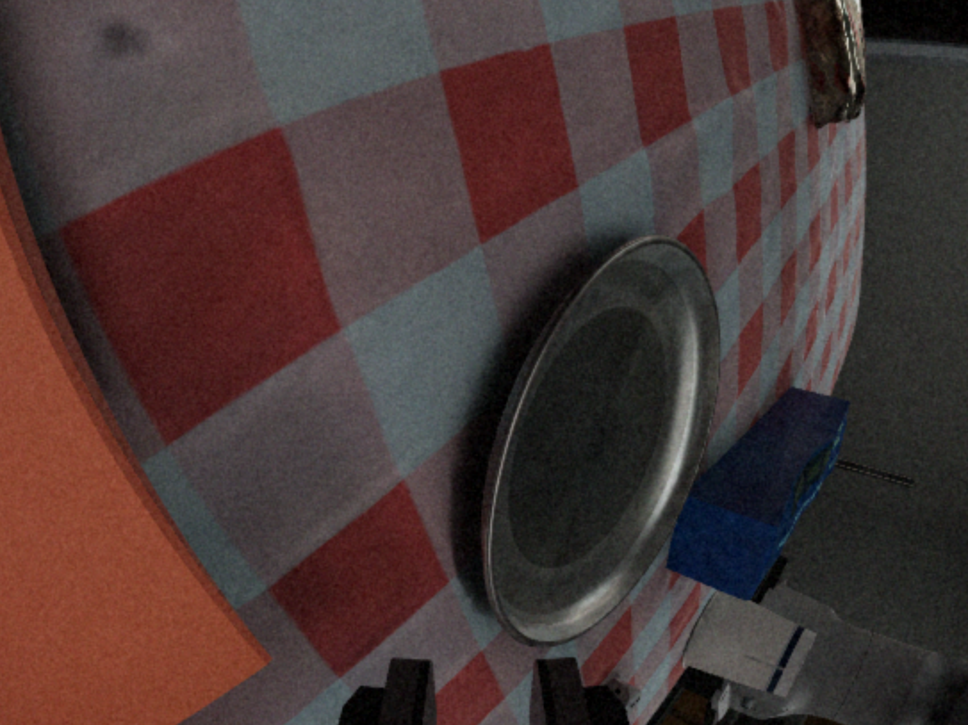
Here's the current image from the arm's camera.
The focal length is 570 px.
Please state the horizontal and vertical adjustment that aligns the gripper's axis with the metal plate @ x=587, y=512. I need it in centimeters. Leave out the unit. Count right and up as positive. [3.7, -2.7]
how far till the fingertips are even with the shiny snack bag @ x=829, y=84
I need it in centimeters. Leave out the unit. 27.3
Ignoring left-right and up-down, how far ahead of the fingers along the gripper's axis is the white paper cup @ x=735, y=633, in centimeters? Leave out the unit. 21.1
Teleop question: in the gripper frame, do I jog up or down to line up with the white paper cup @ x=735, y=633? down
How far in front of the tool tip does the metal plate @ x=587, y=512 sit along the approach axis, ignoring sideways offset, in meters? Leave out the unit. 0.107
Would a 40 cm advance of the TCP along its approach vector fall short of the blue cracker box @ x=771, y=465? no
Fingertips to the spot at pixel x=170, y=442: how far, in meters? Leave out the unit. 0.071
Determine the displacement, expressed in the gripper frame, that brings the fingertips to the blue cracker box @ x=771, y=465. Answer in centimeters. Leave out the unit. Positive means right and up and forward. [16.1, -6.2, 19.1]
